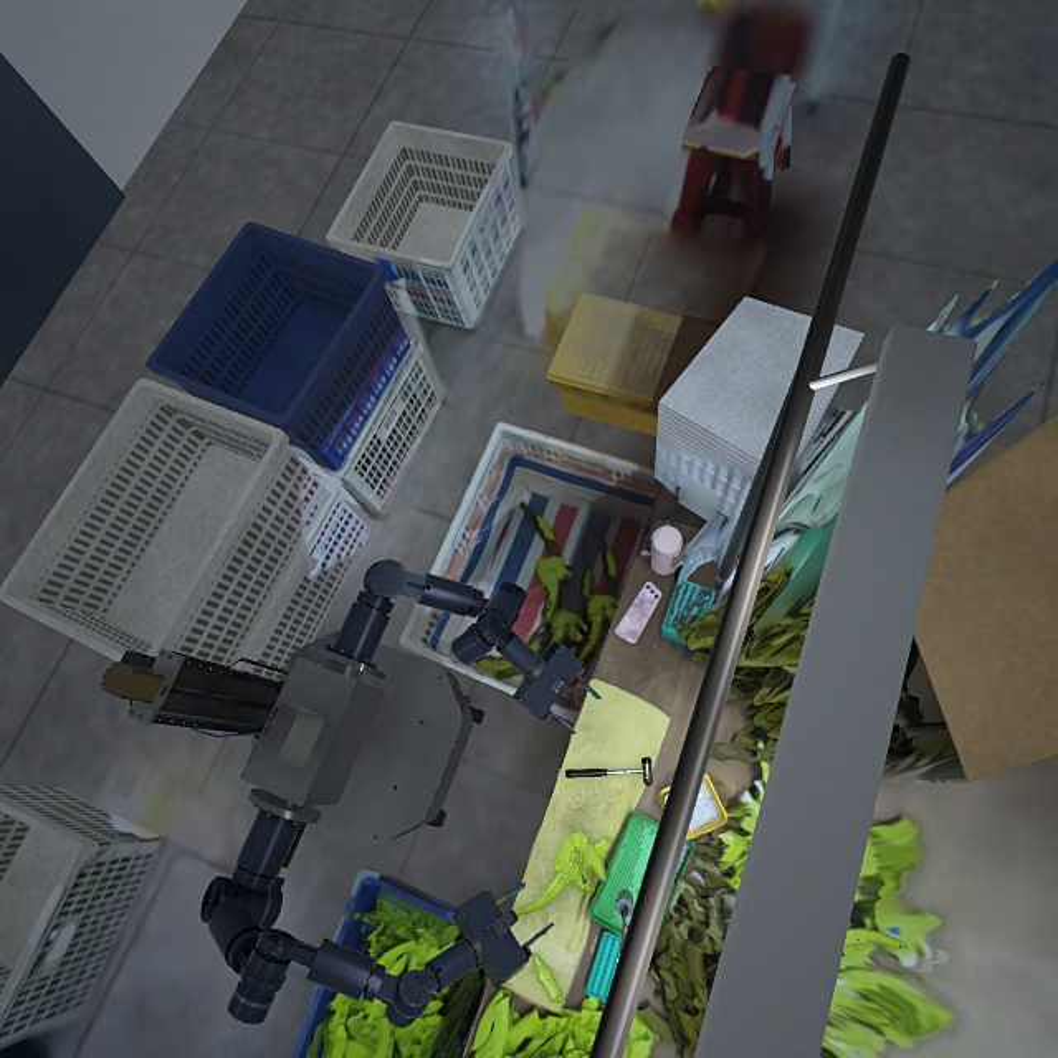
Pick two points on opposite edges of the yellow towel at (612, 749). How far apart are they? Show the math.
Actual size ~ 32.3 cm
Edges: (586, 826), (631, 694)
Size in the image = sqrt((631 - 586)**2 + (826 - 694)**2) = 139 px
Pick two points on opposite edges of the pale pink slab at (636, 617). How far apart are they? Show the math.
Actual size ~ 15.7 cm
Edges: (623, 639), (656, 587)
Size in the image = sqrt((656 - 623)**2 + (639 - 587)**2) = 62 px
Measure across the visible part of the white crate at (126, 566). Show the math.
Actual size ~ 75.1 cm
Edges: (102, 653), (236, 411)
Size in the image = sqrt((236 - 102)**2 + (653 - 411)**2) = 277 px
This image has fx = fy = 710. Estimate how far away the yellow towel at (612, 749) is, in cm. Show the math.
Distance = focal length * actual size / size in the image = 710 * 32.3 / 139 = 165.0 cm
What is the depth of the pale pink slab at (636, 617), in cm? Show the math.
Distance = focal length * actual size / size in the image = 710 * 15.7 / 62 = 179.8 cm
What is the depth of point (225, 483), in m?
2.437
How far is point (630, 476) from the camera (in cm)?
230.3
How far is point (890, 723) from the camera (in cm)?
59.4
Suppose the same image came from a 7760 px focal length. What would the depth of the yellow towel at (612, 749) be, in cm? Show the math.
Distance = focal length * actual size / size in the image = 7760 * 32.3 / 139 = 1803.2 cm
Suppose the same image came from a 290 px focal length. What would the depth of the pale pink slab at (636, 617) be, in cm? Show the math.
Distance = focal length * actual size / size in the image = 290 * 15.7 / 62 = 73.4 cm
